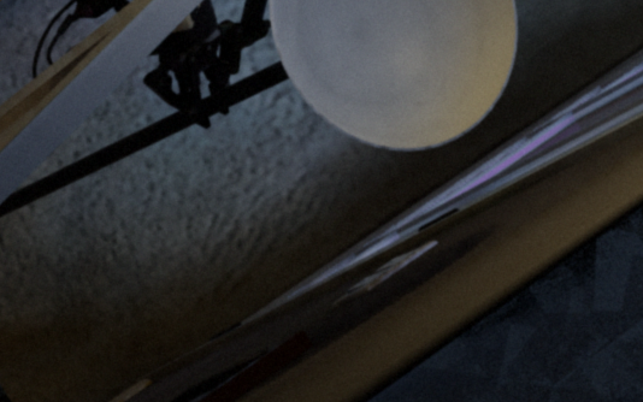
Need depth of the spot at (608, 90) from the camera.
Around 5.40 metres
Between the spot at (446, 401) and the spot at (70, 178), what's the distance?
Around 0.70 metres
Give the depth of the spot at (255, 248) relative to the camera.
Around 5.67 metres
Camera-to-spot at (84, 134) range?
Around 5.60 metres
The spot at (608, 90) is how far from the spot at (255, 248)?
Around 0.63 metres
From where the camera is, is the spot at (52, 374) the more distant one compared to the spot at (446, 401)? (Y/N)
Y
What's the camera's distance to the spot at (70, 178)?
Around 4.61 metres
